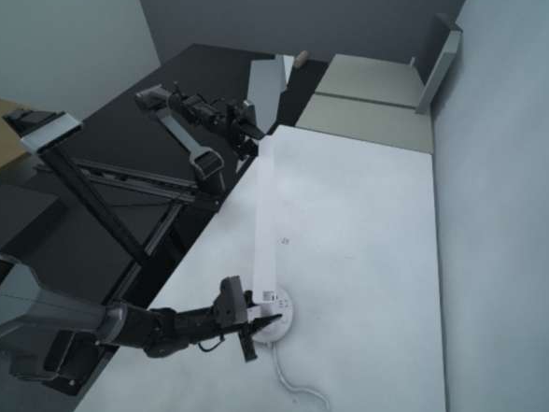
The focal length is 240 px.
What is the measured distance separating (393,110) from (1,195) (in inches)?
70.42

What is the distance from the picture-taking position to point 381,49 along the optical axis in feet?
5.785

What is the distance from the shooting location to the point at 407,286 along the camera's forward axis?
712 millimetres

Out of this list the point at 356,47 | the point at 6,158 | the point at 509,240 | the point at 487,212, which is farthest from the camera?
the point at 356,47

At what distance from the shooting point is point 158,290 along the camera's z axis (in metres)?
1.192

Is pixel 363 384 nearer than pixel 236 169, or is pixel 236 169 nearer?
pixel 363 384

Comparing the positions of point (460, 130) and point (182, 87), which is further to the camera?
point (182, 87)

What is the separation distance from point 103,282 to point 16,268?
50.0 cm

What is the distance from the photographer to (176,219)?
93.6cm

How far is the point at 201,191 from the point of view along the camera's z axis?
0.905m

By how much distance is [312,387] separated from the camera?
0.563m

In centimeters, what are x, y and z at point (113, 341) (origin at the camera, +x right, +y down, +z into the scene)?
(-23.9, 20.0, 36.1)

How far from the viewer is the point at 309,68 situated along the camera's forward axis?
1.862m

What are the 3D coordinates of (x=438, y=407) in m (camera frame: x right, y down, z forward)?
(0.355, 0.435, 0.544)

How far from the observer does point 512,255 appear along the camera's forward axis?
50.7 centimetres

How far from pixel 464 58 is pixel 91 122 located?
6.512 feet

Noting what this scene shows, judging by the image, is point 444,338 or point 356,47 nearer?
point 444,338

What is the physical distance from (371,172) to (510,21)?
649mm

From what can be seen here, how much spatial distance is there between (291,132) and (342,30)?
1160mm

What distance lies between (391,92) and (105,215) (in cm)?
161.1

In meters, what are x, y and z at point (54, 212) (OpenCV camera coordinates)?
(-0.793, 0.022, 0.861)

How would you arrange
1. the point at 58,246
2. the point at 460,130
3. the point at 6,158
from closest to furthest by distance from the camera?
the point at 58,246
the point at 460,130
the point at 6,158

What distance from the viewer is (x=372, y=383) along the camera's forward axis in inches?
22.39
